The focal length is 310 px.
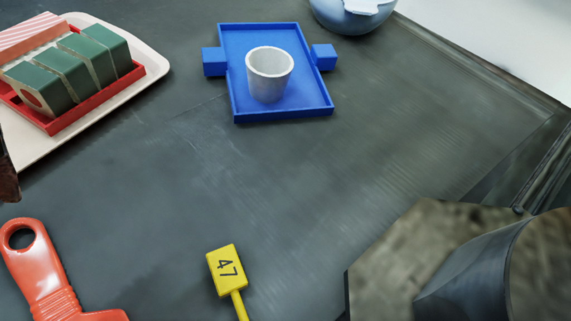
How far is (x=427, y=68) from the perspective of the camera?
0.387 meters

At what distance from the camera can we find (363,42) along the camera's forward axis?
1.322 ft

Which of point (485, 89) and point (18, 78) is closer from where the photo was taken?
point (18, 78)

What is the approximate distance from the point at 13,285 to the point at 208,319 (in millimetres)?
125

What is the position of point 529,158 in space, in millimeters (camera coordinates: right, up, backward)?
(253, 2, -320)

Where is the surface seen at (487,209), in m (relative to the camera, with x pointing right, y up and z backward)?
(0.153, -0.037, -0.234)

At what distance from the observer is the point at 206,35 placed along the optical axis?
0.370 metres

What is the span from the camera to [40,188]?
23.4cm

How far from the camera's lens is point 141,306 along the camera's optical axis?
0.648ft

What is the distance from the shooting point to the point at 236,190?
0.254 meters

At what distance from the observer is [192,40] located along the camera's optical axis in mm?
361

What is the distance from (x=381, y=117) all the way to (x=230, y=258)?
21.2 cm

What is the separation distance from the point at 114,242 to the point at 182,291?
61 mm

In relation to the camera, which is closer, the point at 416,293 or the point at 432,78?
the point at 416,293

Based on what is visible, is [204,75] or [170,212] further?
[204,75]

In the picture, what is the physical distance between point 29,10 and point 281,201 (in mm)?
369

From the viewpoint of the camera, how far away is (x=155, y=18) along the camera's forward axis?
377mm
